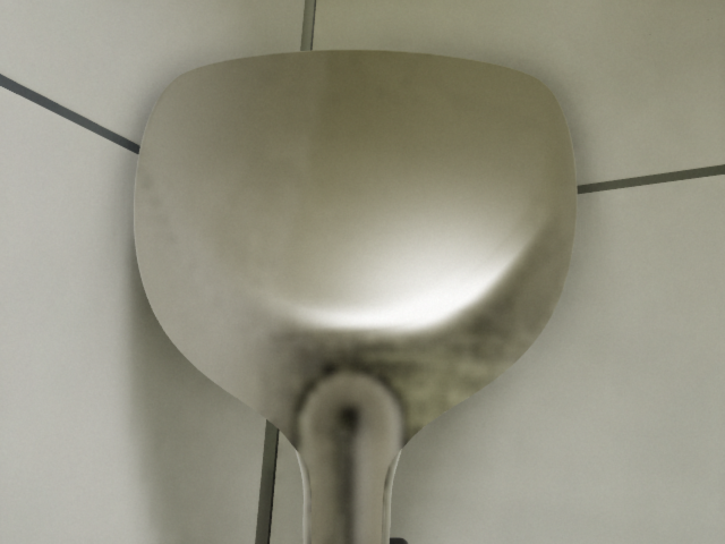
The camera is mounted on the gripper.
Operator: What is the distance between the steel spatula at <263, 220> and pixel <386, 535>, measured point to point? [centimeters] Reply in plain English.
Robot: I'd say 6.0 cm.
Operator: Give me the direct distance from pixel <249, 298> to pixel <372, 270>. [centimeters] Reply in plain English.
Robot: About 2.2 cm apart.
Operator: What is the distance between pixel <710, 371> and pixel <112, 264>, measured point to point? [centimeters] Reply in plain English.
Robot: I'd say 13.5 cm.
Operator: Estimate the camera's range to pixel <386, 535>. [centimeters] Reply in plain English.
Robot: Pixel <386, 535> sits about 9.1 cm away.
